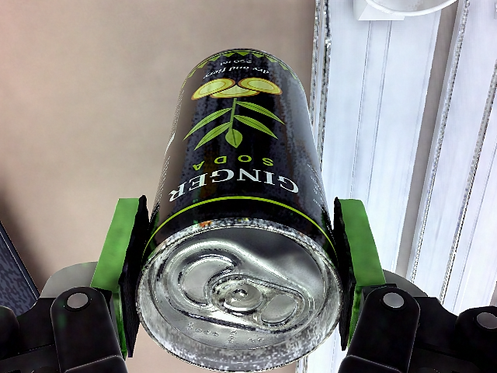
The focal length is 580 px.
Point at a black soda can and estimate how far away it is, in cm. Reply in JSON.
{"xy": [214, 200], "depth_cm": 13.8}
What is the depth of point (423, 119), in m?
0.360
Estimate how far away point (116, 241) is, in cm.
14.8
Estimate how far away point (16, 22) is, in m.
0.328
